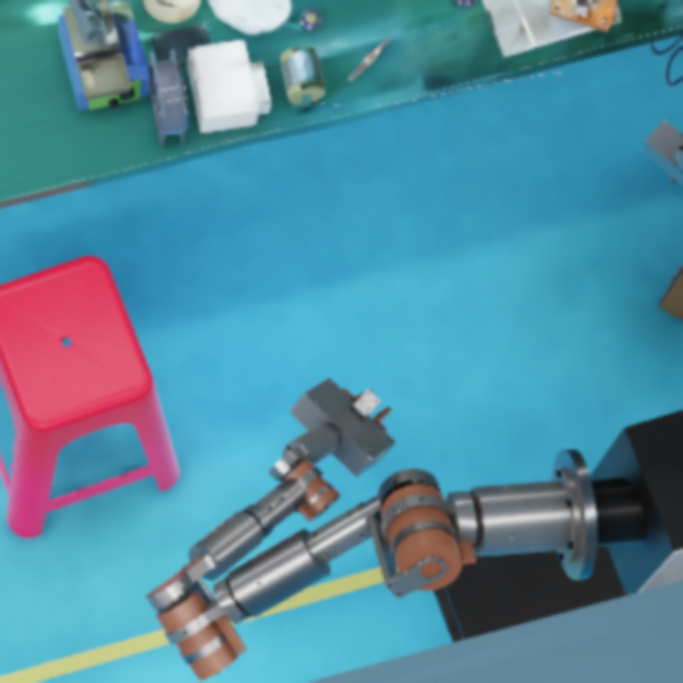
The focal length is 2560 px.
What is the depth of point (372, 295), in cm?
483.3
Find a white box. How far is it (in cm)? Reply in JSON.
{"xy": [217, 101], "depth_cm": 418.0}
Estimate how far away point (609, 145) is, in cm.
493.9
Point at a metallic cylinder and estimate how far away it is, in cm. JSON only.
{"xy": [298, 59], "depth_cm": 420.4}
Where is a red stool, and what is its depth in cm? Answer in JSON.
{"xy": [12, 313], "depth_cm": 433.5}
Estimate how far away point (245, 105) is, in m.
4.179
